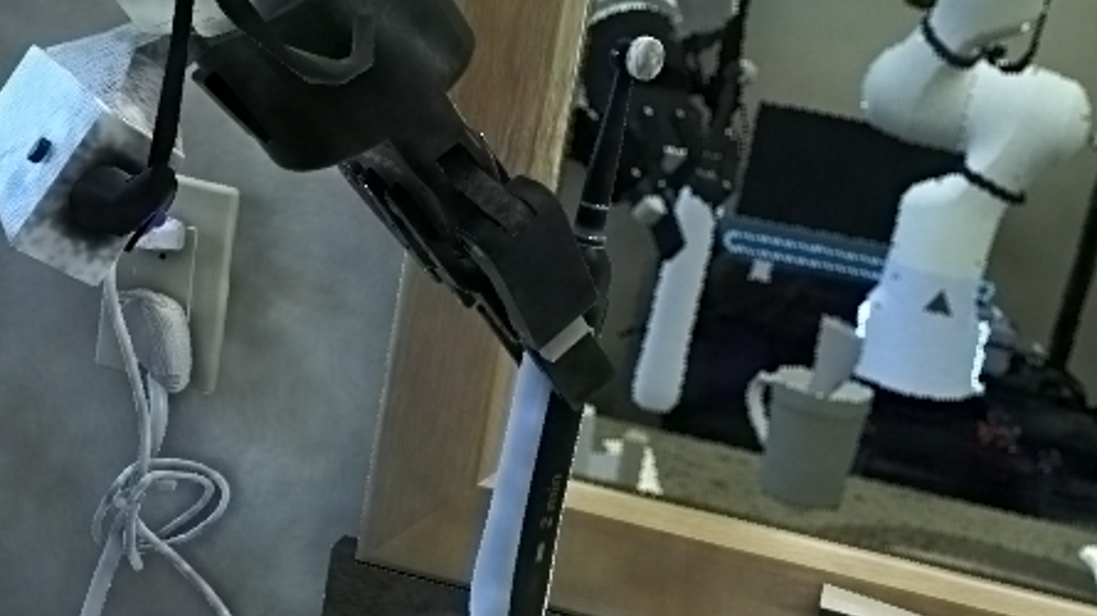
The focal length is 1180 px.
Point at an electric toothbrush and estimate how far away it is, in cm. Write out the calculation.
Position in the image: (531, 494)
Edges: (493, 494), (561, 508)
Size in pixels = √((561 - 493)² + (508 - 494)²) = 69 px
True size ≈ 2.6 cm
Depth = focal length × true size / size in pixels = 1180 × 2.6 / 69 = 44.5 cm
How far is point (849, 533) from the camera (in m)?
0.607
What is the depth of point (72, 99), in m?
0.294
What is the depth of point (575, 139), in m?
0.598
